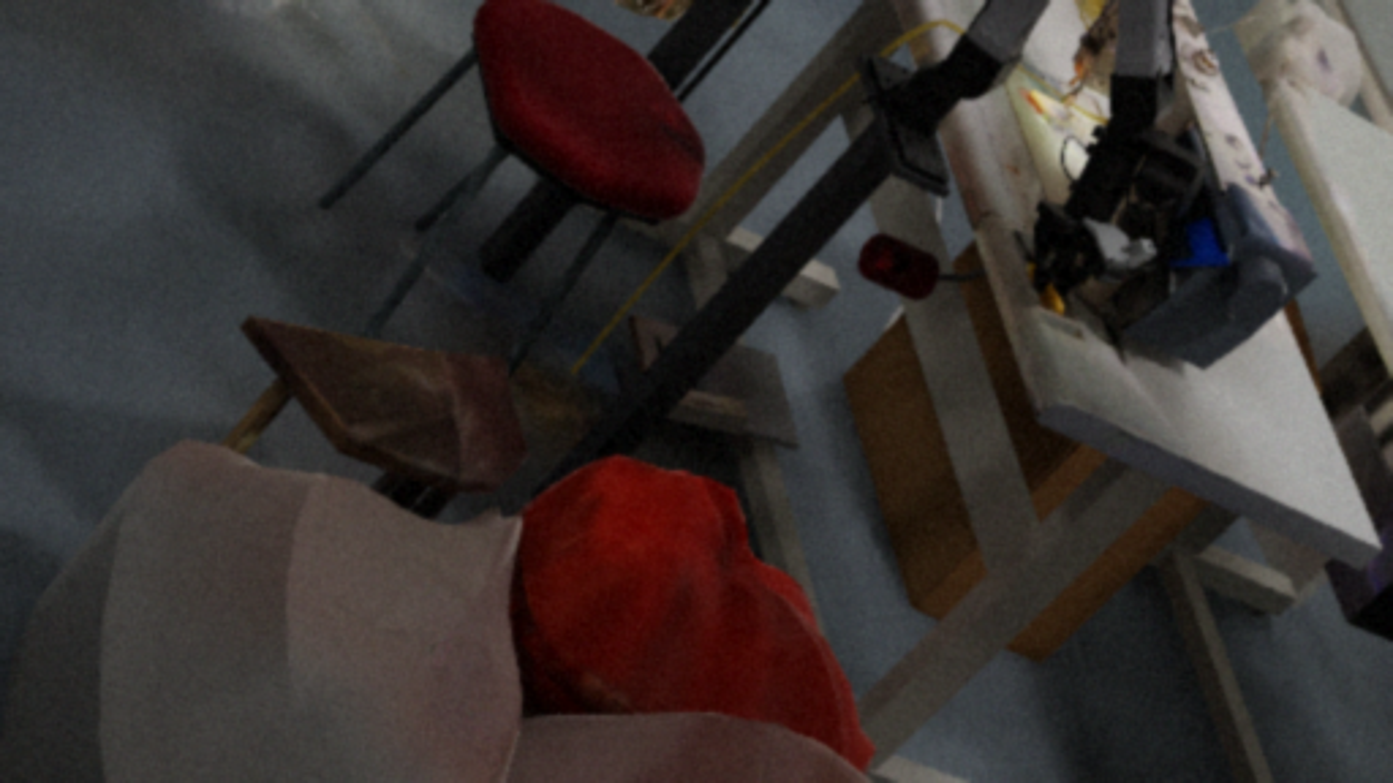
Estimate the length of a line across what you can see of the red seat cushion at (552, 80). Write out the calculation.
Real size ≈ 34.8 cm
Edge pixels: (473, 21), (698, 190)
Size in the image = √((698 − 473)² + (190 − 21)²) = 281 px
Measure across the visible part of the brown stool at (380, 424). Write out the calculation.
Real size ≈ 31.8 cm
Edge pixels: (256, 404), (527, 449)
Size in the image = √((527 − 256)² + (449 − 404)²) = 275 px
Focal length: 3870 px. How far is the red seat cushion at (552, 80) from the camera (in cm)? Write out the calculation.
Distance = focal length × real size / size in the image = 3870 × 34.8 / 281 = 479.3 cm
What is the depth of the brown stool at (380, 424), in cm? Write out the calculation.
Distance = focal length × real size / size in the image = 3870 × 31.8 / 275 = 447.5 cm
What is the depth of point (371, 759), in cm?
381.9
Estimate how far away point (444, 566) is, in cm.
405.2
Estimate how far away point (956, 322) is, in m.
5.086
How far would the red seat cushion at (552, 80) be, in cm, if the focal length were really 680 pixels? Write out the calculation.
Distance = focal length × real size / size in the image = 680 × 34.8 / 281 = 84.2 cm
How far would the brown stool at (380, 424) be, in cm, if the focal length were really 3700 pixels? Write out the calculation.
Distance = focal length × real size / size in the image = 3700 × 31.8 / 275 = 427.9 cm
